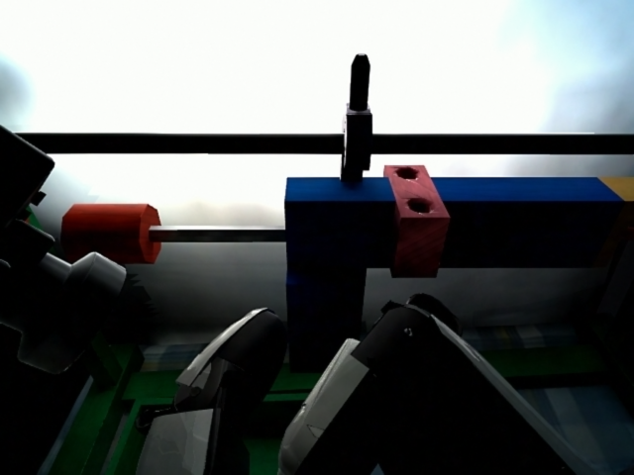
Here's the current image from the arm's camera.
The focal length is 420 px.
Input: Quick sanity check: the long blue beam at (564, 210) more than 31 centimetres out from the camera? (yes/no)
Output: No.
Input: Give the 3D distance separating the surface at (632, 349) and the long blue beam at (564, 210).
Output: 27.3 centimetres.
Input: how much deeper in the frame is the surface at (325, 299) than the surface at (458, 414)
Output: 6.3 centimetres.
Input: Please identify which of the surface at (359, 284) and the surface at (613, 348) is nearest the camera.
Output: The surface at (359, 284).
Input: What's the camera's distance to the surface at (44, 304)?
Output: 6.2 centimetres.
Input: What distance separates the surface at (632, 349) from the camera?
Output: 33.4 centimetres.
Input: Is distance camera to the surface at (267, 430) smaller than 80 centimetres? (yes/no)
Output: Yes.
